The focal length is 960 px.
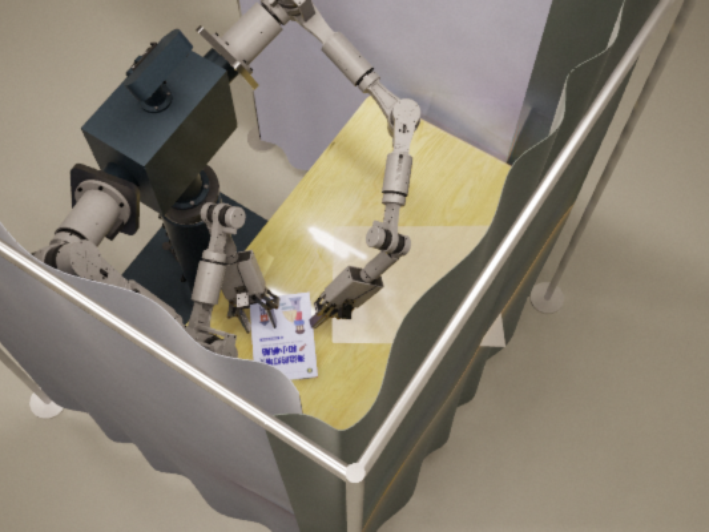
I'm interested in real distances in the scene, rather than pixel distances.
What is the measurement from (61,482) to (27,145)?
3.902 feet

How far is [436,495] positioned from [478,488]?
12.6cm

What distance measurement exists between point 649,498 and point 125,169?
1.846 metres

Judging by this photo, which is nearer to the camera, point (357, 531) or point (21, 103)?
point (357, 531)

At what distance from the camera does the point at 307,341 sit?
227.4cm

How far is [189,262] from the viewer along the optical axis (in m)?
2.523

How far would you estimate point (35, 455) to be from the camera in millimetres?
2921

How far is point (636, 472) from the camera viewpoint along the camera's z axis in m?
2.899

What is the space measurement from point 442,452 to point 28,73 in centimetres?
198.7

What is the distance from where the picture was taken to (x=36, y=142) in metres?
3.368

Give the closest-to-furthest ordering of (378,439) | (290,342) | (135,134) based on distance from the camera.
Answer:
1. (378,439)
2. (135,134)
3. (290,342)

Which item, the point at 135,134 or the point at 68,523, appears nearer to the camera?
the point at 135,134

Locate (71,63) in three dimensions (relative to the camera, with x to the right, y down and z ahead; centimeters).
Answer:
(-102.2, -73.2, 350.6)

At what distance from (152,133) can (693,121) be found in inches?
86.81

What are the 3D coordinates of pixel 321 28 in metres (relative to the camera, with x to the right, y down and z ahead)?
(-0.074, -0.529, 2.153)

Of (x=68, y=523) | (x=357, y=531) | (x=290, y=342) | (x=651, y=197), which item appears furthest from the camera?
(x=651, y=197)

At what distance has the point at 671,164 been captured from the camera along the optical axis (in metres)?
3.341

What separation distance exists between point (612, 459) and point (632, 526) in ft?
0.661

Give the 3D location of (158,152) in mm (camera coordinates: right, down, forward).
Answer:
(-387, -225, 1920)

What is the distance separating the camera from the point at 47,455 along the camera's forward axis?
2.921 m

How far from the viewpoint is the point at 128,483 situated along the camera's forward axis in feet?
9.471

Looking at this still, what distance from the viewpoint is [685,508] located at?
2.855m
